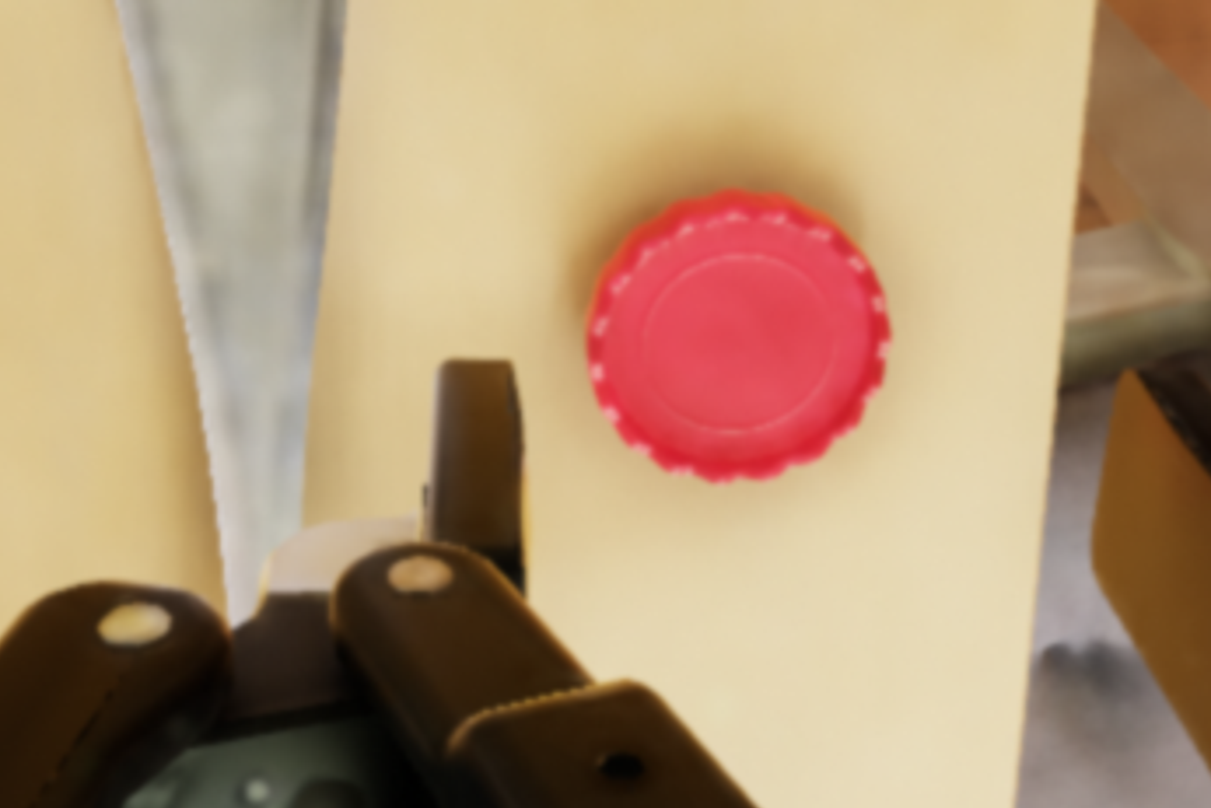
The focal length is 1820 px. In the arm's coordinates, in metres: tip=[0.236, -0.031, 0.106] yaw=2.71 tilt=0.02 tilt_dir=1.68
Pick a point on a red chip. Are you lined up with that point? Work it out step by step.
Red chip: pixel (771, 285)
Where the gripper would land: (768, 344)
Gap right in the image ~ 0.000 m
Gap up in the image ~ 0.008 m
Image right, in the arm's axes = (cos(yaw), sin(yaw)) = (cos(2.71), sin(2.71)) = (-0.908, 0.418)
Image up, in the arm's axes = (-sin(yaw), cos(yaw)) = (-0.418, -0.908)
Move = gap right * image right + gap up * image up = 0.000 * (-0.908, 0.418) + 0.008 * (-0.418, -0.908) = (-0.003, -0.007) m
Target = tip + move = (0.236, -0.031) + (-0.003, -0.007) = (0.233, -0.038) m
Distance to move = sqrt((-0.003)**2 + (-0.007)**2) = 0.008 m
Lined up (within 0.02 m)? 0.008 < 0.02, so yes
